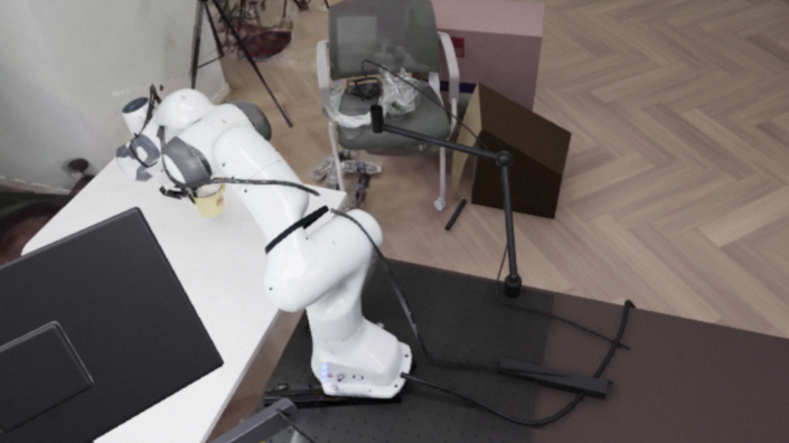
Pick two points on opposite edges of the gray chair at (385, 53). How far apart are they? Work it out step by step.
Actual size ≈ 59.2 cm
Edges: (316, 52), (455, 56)
Apparent size = √((455 - 316)² + (56 - 52)²) = 139 px
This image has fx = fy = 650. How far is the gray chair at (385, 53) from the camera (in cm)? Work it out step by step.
Distance = focal length · actual size / apparent size = 650 · 59.2 / 139 = 276.8 cm
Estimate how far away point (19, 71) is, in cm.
256.6
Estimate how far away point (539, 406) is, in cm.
145.7
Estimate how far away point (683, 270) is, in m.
2.80
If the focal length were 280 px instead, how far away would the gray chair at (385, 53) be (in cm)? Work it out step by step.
Distance = focal length · actual size / apparent size = 280 · 59.2 / 139 = 119.3 cm
